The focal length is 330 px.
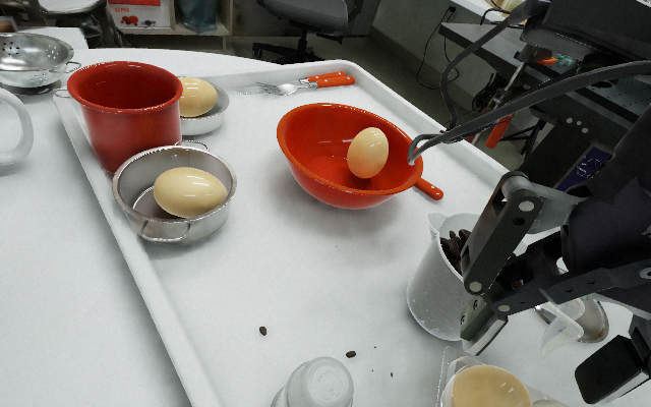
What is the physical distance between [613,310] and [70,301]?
503 mm

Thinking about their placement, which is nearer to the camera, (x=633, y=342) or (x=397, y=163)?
(x=633, y=342)

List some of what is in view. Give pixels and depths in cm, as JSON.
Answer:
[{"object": "white mug", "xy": [24, 148], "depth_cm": 30.4}, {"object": "steel colander", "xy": [14, 72], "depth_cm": 35.6}, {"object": "red mug", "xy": [142, 117], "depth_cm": 28.7}, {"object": "utensil", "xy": [333, 75], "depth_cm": 58.1}]

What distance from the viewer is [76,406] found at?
202 millimetres

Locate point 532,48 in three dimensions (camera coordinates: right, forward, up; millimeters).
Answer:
(322, 521, 241)

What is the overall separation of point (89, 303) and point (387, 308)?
0.23 meters

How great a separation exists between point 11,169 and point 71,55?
0.547ft

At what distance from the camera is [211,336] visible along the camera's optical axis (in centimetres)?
24.3

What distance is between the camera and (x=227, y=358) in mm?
235

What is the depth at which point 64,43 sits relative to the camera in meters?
0.41

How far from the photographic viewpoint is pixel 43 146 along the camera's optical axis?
0.34 metres

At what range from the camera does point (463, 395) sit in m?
0.21

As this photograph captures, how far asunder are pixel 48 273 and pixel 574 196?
1.116 ft

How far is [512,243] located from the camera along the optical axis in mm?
147

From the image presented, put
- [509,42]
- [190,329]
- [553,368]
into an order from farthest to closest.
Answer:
[509,42] → [553,368] → [190,329]

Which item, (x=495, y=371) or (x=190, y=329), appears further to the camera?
(x=190, y=329)

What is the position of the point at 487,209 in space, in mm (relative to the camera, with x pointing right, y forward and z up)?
(79, 163, -3)

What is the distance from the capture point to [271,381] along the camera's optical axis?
0.23m
